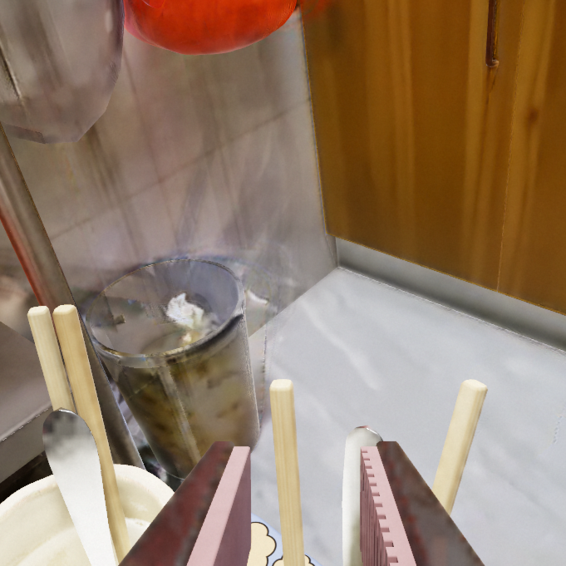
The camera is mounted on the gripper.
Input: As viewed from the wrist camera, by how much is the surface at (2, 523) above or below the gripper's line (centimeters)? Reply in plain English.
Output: According to the wrist camera, the surface at (2, 523) sits relative to the claw's center line at 5.2 cm down.
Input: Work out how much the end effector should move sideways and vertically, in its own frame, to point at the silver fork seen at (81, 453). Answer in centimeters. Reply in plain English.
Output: In the gripper's frame, pointing the fingers straight at the silver fork seen at (81, 453) calls for a shift of 7.9 cm left and 2.5 cm down.
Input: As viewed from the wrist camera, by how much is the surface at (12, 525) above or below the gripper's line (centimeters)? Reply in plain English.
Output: According to the wrist camera, the surface at (12, 525) sits relative to the claw's center line at 5.4 cm down.
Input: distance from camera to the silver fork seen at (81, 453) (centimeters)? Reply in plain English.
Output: Seen from the camera, the silver fork seen at (81, 453) lies at a depth of 22.4 cm.
